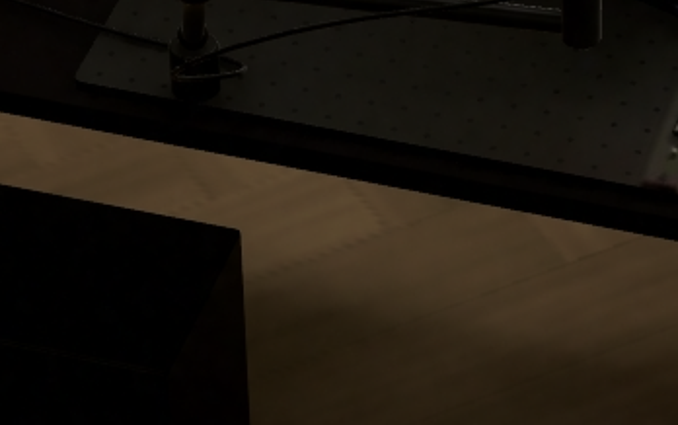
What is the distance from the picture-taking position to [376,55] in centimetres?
459.7

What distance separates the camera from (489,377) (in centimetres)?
542.6

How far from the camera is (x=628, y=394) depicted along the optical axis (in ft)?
17.713

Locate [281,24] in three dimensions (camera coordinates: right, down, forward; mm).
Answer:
(-51, -166, 4634)

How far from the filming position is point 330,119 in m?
4.530

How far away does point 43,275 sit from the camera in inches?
195.71

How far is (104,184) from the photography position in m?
5.688

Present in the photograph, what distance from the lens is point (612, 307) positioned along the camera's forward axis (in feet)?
18.062

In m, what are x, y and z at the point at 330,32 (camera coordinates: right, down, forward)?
(-0.008, -0.159, 4.624)

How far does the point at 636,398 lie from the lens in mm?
5394

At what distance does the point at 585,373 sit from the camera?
542.6cm
